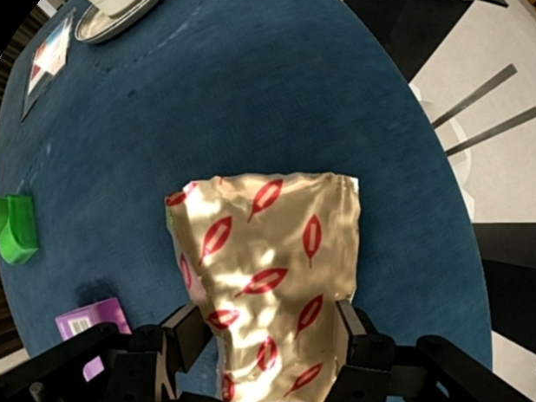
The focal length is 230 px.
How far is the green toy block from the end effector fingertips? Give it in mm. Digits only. 273
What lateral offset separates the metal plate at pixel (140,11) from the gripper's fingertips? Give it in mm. 146 to the left
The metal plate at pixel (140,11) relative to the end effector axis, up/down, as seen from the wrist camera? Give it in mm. 261 up
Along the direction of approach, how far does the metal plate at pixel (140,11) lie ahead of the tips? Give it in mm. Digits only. 39
